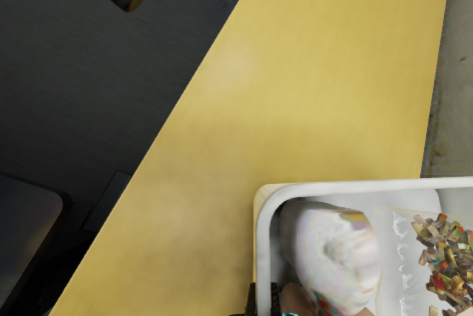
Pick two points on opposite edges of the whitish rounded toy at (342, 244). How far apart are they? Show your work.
Real size: about 6.1 cm
Edge pixels: (296, 273), (372, 227)
Size in the image = sqrt((372 - 296)^2 + (273 - 227)^2) = 89 px
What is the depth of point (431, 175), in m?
0.365
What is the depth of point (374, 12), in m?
0.434
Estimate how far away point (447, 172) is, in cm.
34.2
